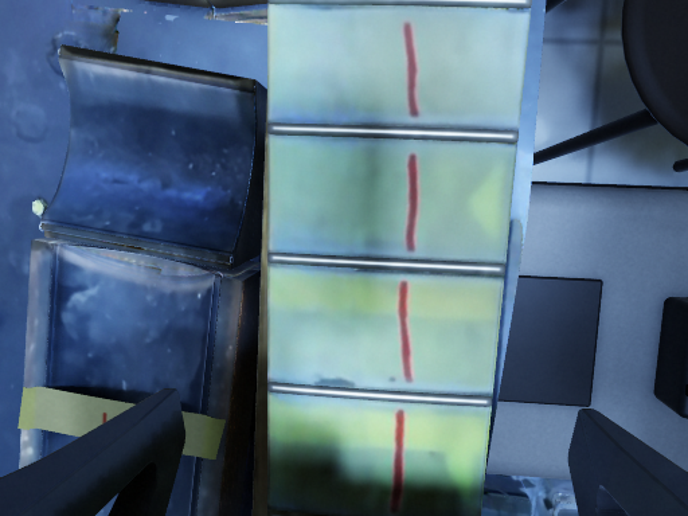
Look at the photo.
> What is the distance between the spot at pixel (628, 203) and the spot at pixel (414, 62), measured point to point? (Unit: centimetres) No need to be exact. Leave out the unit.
82
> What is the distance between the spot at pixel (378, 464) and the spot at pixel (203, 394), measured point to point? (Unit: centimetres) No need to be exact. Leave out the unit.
8
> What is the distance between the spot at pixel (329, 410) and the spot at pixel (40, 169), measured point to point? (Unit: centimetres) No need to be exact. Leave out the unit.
16
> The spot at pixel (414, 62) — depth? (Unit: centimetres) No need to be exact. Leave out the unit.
10
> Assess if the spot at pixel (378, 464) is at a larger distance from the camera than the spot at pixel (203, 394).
no
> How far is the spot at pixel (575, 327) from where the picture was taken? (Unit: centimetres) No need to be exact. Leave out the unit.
83
